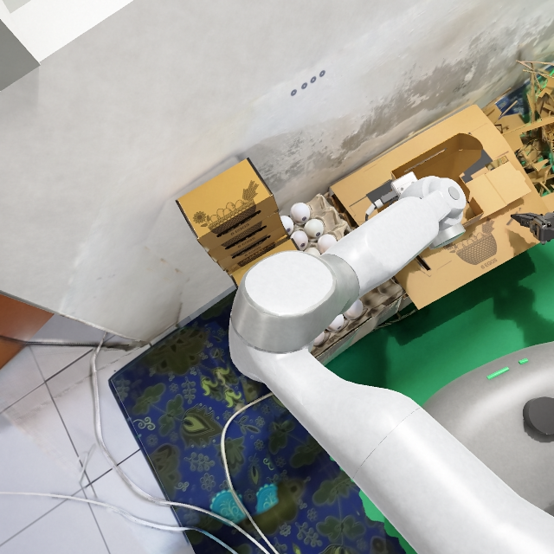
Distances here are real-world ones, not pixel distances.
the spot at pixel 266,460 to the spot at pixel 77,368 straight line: 58.3 cm.
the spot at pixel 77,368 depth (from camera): 125.0 cm.
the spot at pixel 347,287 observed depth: 49.6 cm.
